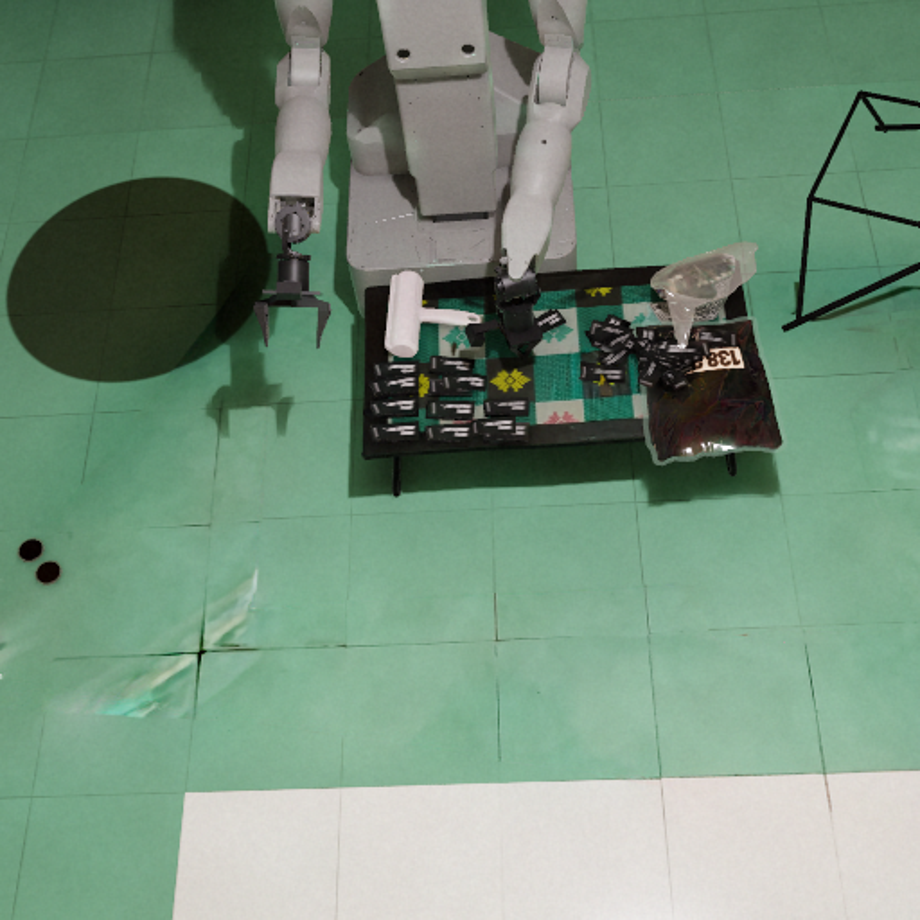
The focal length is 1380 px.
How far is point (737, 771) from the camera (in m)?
2.561
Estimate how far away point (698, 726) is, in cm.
261.4
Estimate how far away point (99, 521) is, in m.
2.977
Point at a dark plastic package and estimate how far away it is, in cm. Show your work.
Pixel: (721, 392)
Opposite edges: (641, 397), (774, 382)
Size in pixels = √((774 − 641)² + (397 − 382)²) = 134 px
True size ≈ 25.7 cm
Depth = focal length × true size ÷ size in pixels = 1380 × 25.7 ÷ 134 = 264.7 cm
